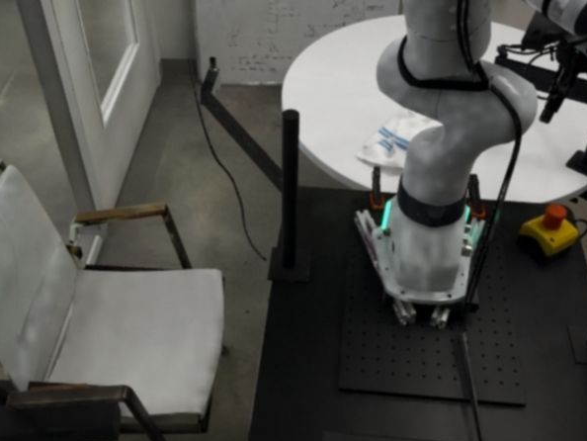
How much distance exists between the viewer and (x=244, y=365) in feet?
6.847

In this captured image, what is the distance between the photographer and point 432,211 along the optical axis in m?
1.157

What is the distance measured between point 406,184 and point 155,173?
1.719 metres

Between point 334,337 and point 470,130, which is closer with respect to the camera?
point 470,130

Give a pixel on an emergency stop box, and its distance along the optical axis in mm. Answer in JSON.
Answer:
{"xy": [547, 227], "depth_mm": 1310}

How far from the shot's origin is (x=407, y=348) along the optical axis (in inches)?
46.38

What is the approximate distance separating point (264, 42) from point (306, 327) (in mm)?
2070

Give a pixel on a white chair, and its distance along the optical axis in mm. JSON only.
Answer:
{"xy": [173, 343], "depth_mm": 1651}

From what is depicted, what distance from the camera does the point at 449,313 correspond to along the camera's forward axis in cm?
121.9

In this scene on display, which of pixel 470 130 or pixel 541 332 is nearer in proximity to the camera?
pixel 470 130

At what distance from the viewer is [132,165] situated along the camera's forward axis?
2759 mm

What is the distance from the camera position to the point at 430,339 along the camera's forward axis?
119.1cm

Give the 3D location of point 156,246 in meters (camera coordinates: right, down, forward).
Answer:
(-0.481, 0.092, 2.440)

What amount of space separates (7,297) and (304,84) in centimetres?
93.7

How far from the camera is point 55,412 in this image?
1429 millimetres

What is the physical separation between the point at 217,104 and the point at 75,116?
0.961 meters

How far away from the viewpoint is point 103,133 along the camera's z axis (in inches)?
95.20

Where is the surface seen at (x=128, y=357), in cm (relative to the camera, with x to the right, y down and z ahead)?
(-38.6, 32.1, 163.2)
